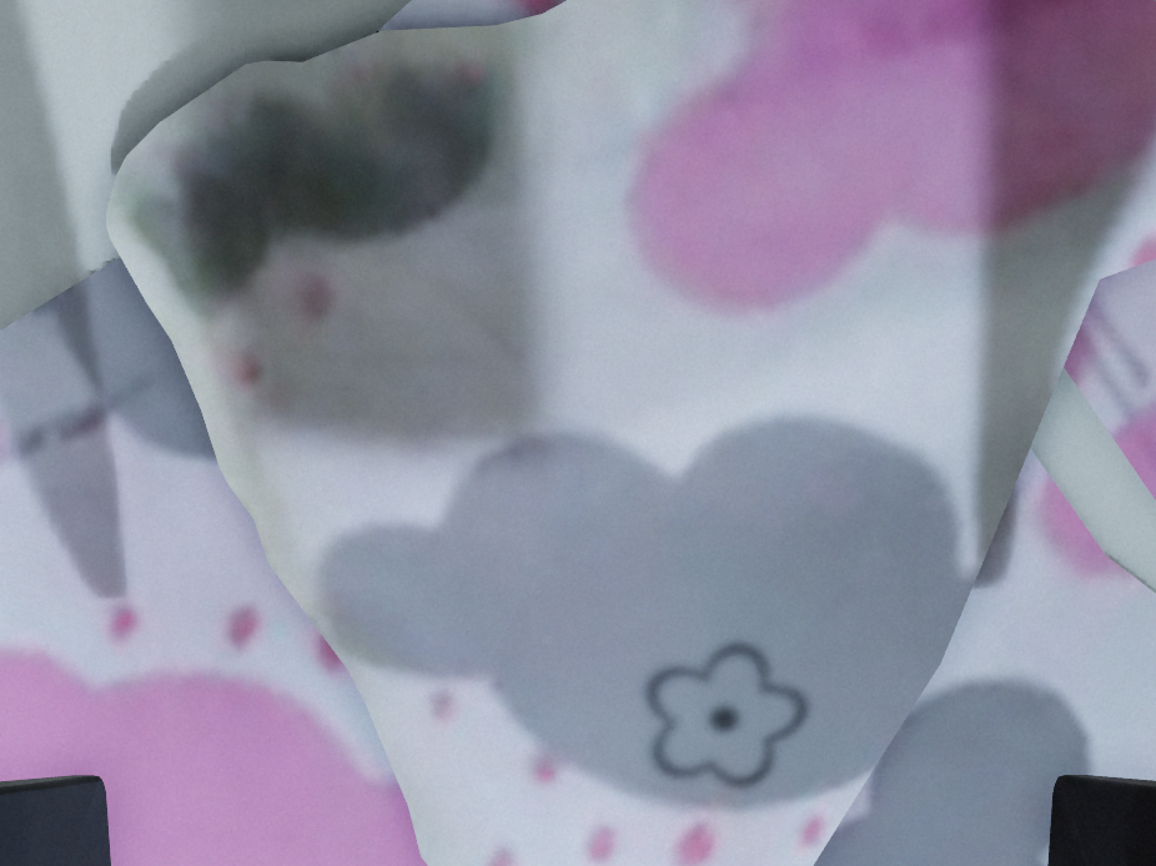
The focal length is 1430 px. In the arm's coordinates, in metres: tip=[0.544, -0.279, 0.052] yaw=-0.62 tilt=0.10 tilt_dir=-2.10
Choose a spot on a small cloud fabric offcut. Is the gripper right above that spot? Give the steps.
Small cloud fabric offcut: pixel (769, 351)
Spot straight below the gripper: (578, 761)
Offset right in the image ≈ 0.016 m
Offset up in the image ≈ 0.040 m
Image right, in the arm's axes = (cos(yaw), sin(yaw)) = (cos(-0.62), sin(-0.62)) = (0.814, -0.581)
Image up, in the arm's axes = (-sin(yaw), cos(yaw)) = (0.581, 0.814)
Move = offset right · image right + offset up · image up = 0.016 · (0.814, -0.581) + 0.040 · (0.581, 0.814) = (0.036, 0.023) m
New position = tip + move = (0.544, -0.279) + (0.036, 0.023) = (0.580, -0.256) m
Distance to move = √(0.036² + 0.023²) = 0.043 m
Lined up (within 0.02 m)? 0.043 ≥ 0.02, so no
